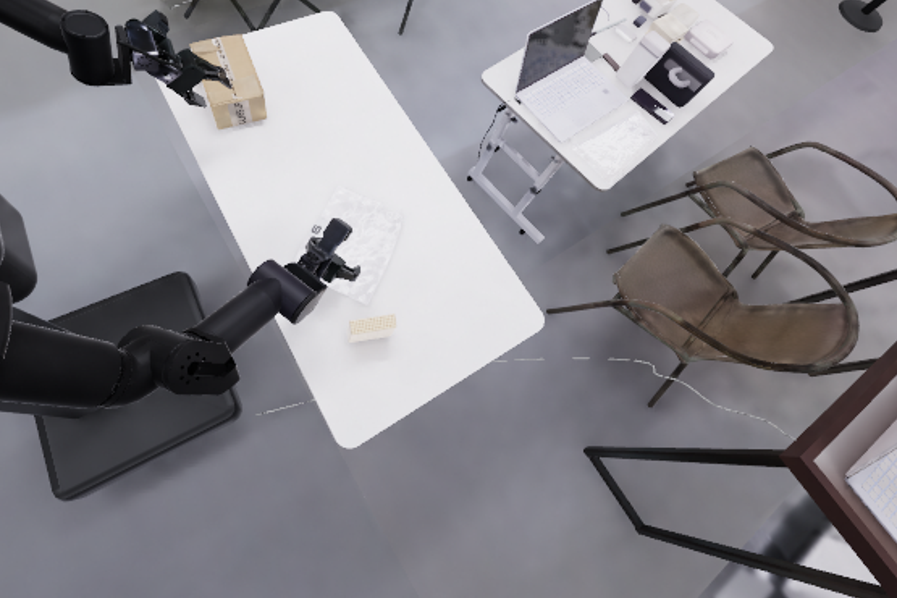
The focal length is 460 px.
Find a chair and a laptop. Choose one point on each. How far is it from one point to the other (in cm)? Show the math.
Chair: pixel (686, 286), depth ≈ 173.0 cm
Laptop: pixel (576, 91), depth ≈ 165.3 cm
Difference in the image plane ≈ 83.4 cm
Depth difference = 173.0 - 165.3 = 7.7 cm
Total distance = sqrt(difference in the image plane^2 + depth difference^2) = sqrt(83.4^2 + 7.7^2) = 83.8 cm
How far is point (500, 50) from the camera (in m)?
2.663
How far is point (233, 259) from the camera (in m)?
1.956
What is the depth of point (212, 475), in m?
1.632
